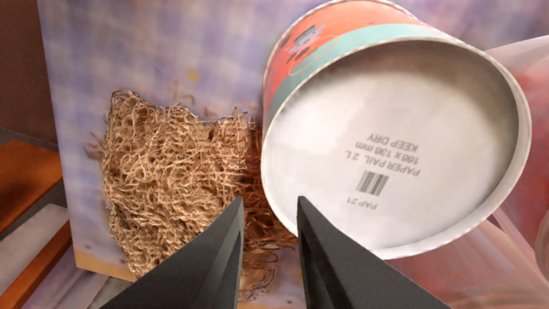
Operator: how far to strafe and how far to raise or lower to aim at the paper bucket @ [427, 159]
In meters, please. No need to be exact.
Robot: right by 0.08, up by 0.01
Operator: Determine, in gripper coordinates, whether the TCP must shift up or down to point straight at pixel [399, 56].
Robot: up
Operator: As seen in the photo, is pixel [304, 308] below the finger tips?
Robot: yes
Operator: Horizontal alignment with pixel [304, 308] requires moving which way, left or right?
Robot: right
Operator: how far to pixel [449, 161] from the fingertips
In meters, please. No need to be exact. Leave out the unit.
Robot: 0.10
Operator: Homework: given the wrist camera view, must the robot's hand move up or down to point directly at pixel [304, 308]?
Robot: down
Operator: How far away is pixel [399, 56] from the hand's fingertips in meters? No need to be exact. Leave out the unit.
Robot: 0.09
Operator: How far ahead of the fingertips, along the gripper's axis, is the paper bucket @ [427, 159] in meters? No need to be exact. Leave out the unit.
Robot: 0.03
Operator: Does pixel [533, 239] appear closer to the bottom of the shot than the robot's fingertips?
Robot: yes
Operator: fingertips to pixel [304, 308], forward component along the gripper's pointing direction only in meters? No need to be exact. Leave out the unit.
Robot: 0.16
